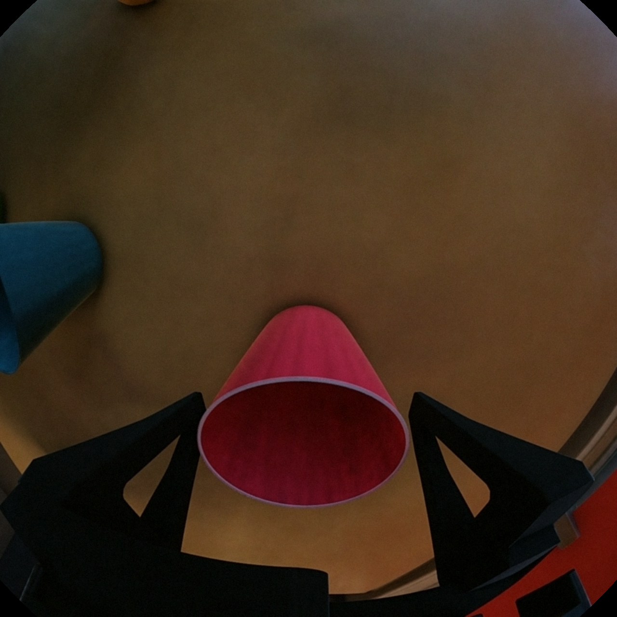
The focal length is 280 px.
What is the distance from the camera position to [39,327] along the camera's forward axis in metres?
0.092

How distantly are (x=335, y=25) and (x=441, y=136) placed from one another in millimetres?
86

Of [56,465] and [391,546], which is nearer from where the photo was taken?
[56,465]

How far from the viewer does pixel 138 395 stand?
0.632 ft

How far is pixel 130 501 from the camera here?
0.909 feet

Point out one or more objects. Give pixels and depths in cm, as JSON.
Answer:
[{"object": "pink plastic cup", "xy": [275, 433], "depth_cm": 14.1}]

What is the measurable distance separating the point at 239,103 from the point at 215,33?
2.08 inches

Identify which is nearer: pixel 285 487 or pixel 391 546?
pixel 285 487

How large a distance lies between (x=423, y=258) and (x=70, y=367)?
11.47 inches

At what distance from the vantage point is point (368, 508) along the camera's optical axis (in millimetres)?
254

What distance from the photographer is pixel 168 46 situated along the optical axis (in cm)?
9.9

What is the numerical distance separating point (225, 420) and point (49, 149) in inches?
8.59

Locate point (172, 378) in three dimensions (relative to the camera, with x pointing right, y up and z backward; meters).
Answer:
(-0.098, -0.051, -0.184)

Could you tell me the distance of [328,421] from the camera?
15.0 centimetres

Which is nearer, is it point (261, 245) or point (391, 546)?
point (261, 245)

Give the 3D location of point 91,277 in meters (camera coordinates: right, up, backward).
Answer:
(-0.133, 0.019, -0.138)

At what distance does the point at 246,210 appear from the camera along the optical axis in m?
0.141

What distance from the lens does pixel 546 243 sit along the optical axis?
0.142 metres
